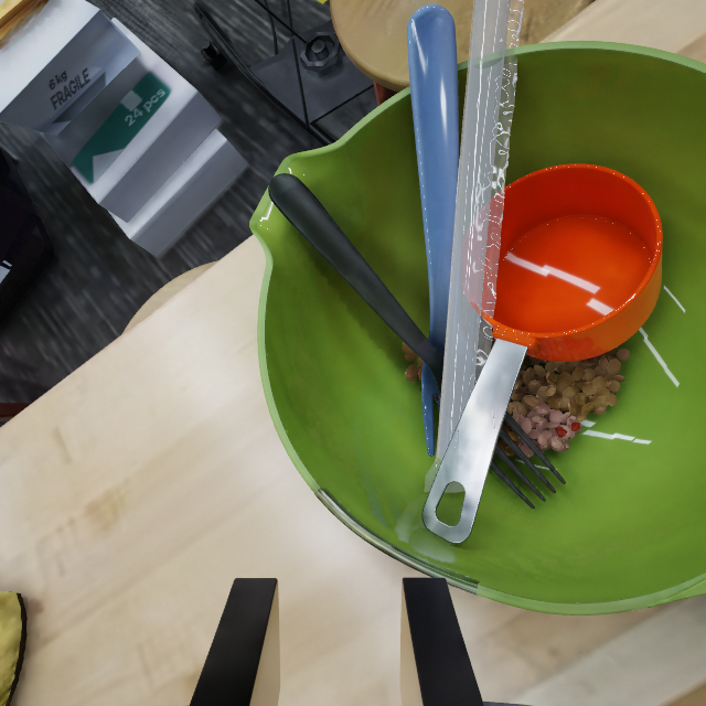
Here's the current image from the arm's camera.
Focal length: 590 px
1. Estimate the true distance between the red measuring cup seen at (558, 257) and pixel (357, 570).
16.7 centimetres
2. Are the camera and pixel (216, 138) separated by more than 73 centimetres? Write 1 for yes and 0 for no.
1
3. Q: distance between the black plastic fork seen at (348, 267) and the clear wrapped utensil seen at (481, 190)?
5.9 centimetres
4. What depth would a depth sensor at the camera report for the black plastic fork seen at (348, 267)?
23.7 centimetres
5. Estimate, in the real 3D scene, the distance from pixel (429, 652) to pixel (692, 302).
21.1 centimetres
